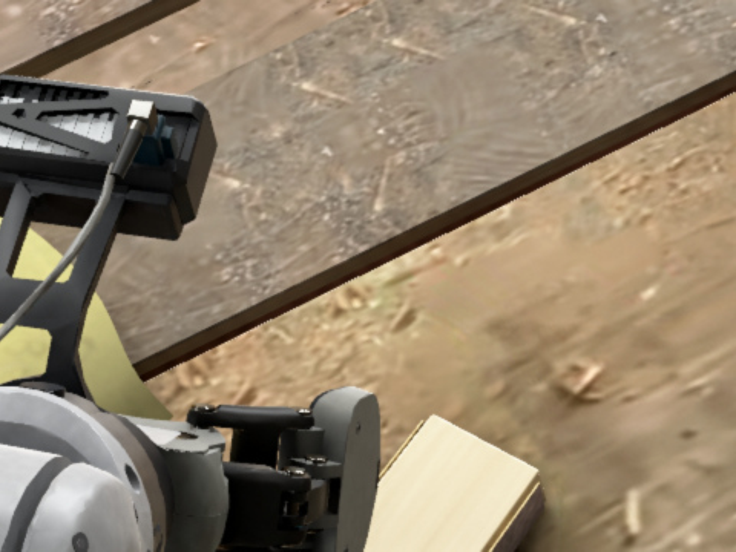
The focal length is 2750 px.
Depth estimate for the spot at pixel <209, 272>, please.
I'd say 1114 mm.
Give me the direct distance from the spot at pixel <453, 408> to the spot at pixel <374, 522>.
approx 69 mm
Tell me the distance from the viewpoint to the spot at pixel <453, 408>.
That's 1057 mm.
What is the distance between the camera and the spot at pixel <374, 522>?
Maybe 1009 mm.
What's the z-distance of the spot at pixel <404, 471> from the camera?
The spot at pixel <404, 471> sits about 1018 mm away.
